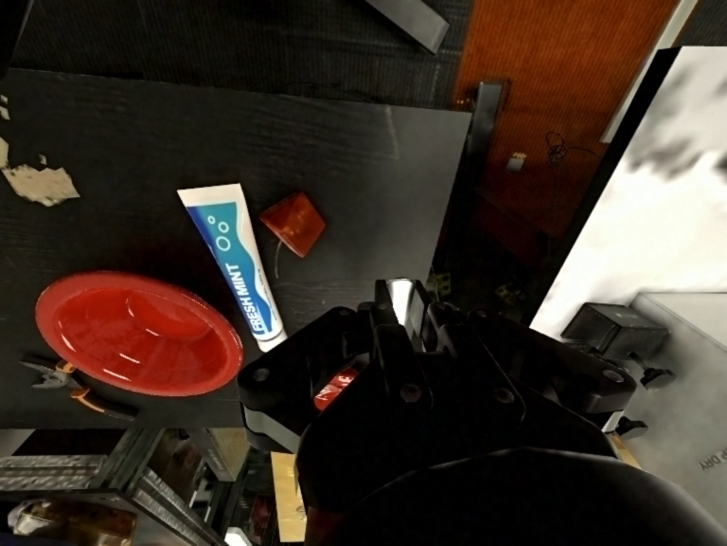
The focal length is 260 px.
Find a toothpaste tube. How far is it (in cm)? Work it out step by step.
Pixel: (258, 304)
Opposite edges: (207, 186), (282, 326)
Apparent size = sqrt((282 - 207)^2 + (326 - 186)^2) = 159 px
True size: about 15.8 cm
Distance = focal length * true size / apparent size = 260 * 15.8 / 159 = 25.8 cm
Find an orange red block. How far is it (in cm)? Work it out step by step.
Pixel: (305, 225)
Opposite edges: (278, 202), (315, 239)
Apparent size = sqrt((315 - 278)^2 + (239 - 202)^2) = 52 px
True size: about 4.6 cm
Distance = focal length * true size / apparent size = 260 * 4.6 / 52 = 23.0 cm
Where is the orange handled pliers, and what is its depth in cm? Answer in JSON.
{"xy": [65, 375], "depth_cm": 33.6}
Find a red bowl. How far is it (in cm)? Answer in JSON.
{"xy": [109, 334], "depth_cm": 28.0}
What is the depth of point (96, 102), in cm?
18.3
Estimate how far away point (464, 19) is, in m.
0.697
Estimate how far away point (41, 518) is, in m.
0.380
